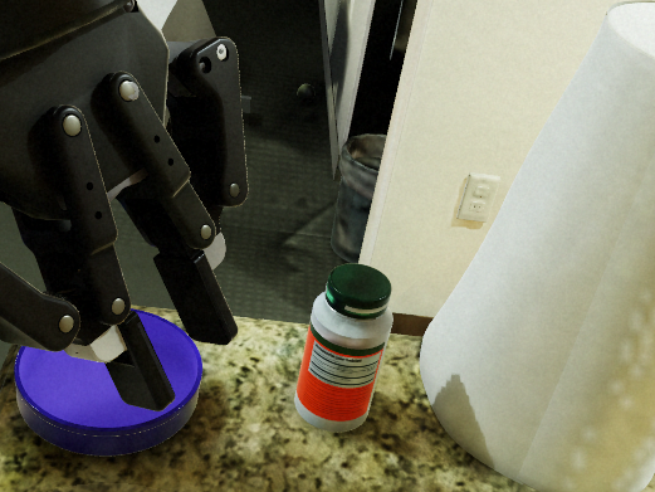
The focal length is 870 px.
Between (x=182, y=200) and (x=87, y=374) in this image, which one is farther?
(x=87, y=374)

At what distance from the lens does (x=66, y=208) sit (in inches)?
10.11

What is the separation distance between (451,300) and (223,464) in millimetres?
197

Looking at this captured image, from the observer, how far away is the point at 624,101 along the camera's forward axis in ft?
1.40

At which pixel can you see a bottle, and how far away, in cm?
[333,337], 52.2 cm

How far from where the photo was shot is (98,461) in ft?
1.68

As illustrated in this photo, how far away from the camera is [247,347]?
618 mm

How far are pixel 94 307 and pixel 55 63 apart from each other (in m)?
0.07

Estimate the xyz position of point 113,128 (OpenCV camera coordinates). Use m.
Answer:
(-0.066, -0.036, 0.267)

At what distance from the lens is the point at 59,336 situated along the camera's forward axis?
0.25 m

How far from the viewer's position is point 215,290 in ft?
1.00

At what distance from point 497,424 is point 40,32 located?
1.327 feet

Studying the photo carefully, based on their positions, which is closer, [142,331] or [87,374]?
[142,331]

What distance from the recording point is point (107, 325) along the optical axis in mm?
272

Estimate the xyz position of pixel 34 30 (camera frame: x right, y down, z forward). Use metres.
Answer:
(-0.075, -0.055, 0.221)

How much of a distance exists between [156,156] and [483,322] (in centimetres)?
30.8

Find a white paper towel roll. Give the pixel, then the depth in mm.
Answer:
[624,155], 434 mm

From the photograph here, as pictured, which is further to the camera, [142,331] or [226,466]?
[226,466]

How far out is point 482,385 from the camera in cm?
54.0
